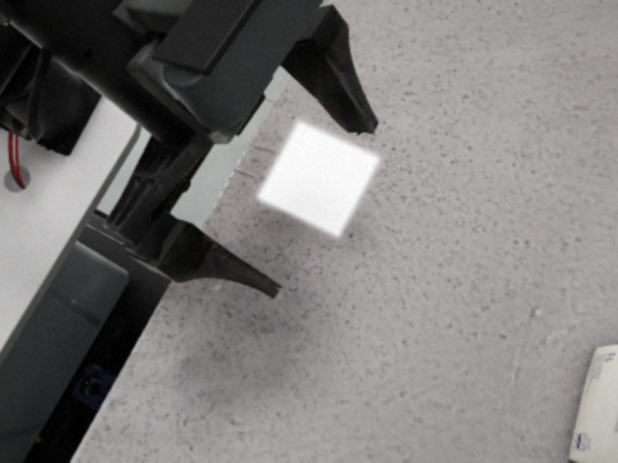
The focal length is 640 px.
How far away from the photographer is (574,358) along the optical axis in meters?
0.436

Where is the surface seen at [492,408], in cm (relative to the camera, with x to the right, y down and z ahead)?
(12.0, 11.7, 43.0)

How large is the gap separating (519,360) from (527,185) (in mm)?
123

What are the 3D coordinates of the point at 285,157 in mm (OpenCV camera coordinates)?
(-18, -55, 478)

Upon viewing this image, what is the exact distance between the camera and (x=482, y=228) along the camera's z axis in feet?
1.508

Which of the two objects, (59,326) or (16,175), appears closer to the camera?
(16,175)

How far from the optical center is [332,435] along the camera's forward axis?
1.406 feet

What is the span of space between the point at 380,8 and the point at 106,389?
87.2cm

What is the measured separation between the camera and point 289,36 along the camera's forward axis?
23.3 cm

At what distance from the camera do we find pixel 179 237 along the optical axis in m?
0.287

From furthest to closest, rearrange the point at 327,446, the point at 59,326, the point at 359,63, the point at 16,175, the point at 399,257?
the point at 59,326 → the point at 16,175 → the point at 359,63 → the point at 399,257 → the point at 327,446

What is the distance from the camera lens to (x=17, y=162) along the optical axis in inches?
22.61

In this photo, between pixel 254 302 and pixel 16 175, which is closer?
pixel 254 302

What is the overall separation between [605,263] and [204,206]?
40.13 inches

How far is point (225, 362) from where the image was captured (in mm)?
443

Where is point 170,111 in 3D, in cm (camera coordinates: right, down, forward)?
(-6.1, -5.3, 27.8)

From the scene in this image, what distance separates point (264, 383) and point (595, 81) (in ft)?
1.068

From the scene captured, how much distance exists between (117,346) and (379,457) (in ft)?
2.757

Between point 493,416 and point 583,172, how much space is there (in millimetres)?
183

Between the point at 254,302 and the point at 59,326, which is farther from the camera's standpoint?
the point at 59,326

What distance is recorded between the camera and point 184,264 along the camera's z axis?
0.946 feet

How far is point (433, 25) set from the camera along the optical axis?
0.500m

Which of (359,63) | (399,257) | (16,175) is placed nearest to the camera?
(399,257)
